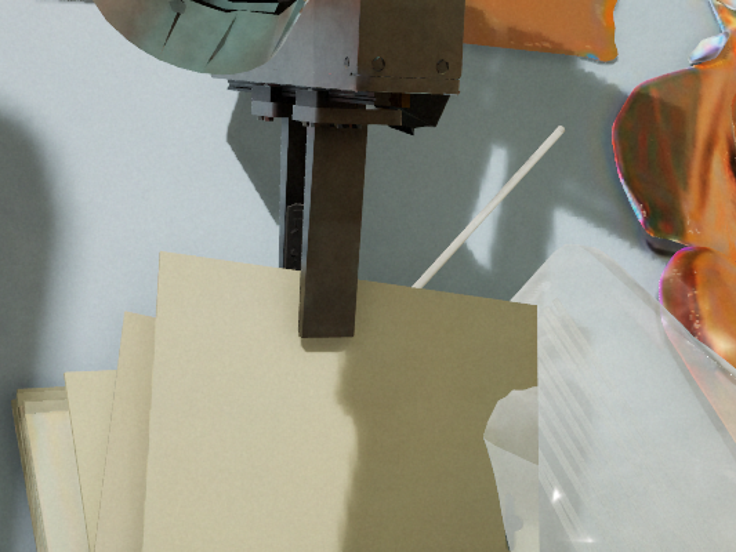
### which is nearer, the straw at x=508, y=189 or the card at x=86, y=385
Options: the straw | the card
the card

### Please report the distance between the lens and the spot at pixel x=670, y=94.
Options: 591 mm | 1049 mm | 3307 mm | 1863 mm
1049 mm

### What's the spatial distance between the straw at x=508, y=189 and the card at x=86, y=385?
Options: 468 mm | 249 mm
249 mm

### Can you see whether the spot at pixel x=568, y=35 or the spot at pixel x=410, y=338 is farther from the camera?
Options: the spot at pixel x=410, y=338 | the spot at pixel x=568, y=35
the spot at pixel x=568, y=35

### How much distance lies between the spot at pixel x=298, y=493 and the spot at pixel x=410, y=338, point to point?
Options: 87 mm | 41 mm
87 mm

